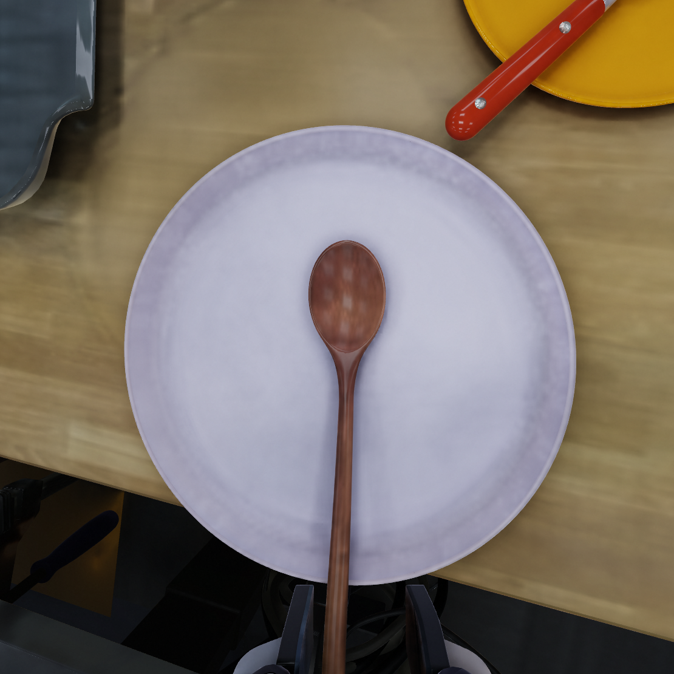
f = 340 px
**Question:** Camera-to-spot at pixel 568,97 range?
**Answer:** Approx. 6.1 inches.

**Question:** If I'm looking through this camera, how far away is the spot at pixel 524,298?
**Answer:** Approx. 6.9 inches.

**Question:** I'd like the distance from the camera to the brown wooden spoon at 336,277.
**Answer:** Approx. 7.6 inches.

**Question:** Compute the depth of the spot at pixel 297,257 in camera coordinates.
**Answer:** Approx. 7.9 inches.

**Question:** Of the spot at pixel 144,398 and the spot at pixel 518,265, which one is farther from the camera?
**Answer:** The spot at pixel 144,398.

